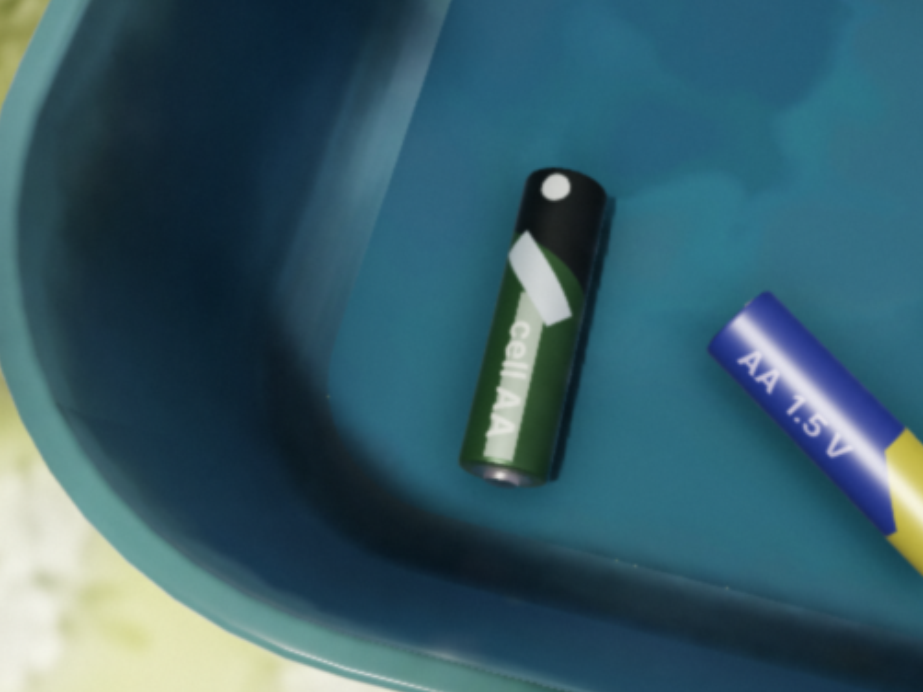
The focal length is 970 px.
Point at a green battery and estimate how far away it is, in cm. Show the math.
Location: (528, 391)
Edges: (498, 487), (574, 171)
Apparent size = √((574 − 498)² + (487 − 171)²) = 325 px
Actual size ≈ 5.1 cm
Depth = focal length × actual size / apparent size = 970 × 5.1 / 325 = 15.2 cm
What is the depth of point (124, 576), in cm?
14.6
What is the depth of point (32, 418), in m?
0.09
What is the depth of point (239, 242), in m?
0.14
